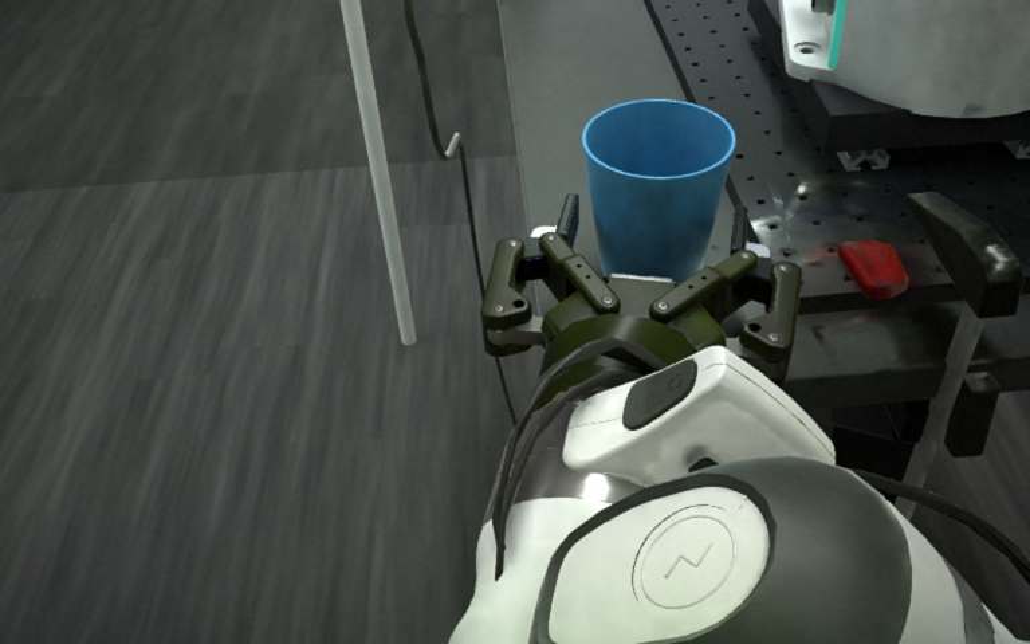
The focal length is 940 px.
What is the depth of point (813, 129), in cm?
57.1
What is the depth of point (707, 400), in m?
0.31
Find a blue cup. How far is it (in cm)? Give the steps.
Position in the image: (667, 211)
Edge pixels: (588, 182), (721, 196)
Apparent size = √((721 − 588)² + (196 − 182)²) = 134 px
True size ≈ 6.7 cm
Distance from the camera = focal length × true size ÷ apparent size = 940 × 6.7 ÷ 134 = 47.0 cm
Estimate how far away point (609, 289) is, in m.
0.43
